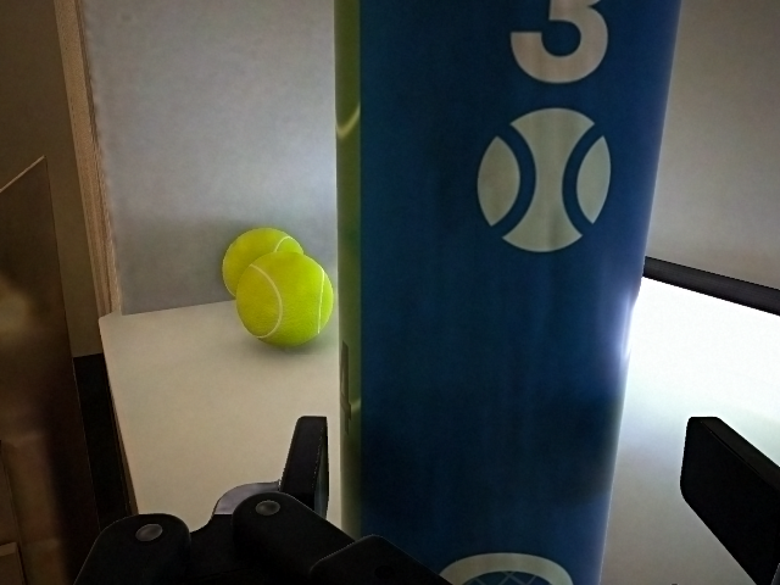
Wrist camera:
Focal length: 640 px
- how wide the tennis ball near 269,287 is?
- Looks like 0.061 meters.
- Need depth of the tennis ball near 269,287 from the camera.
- About 0.395 meters from the camera.
